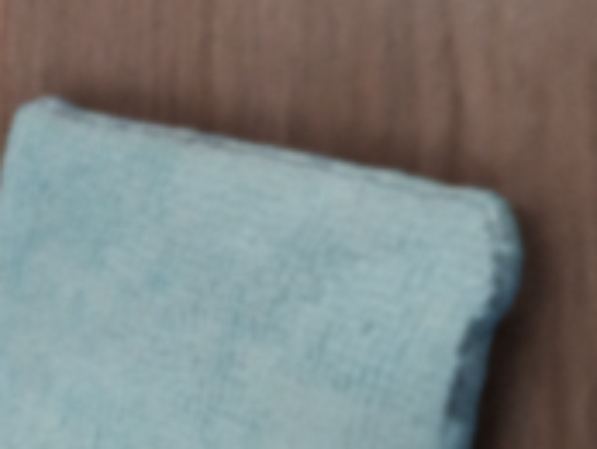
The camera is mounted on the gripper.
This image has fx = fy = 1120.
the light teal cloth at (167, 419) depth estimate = 18.7 cm.
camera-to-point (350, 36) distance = 18.0 cm.
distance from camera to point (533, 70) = 16.3 cm.
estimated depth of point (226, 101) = 19.3 cm.
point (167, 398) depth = 18.7 cm.
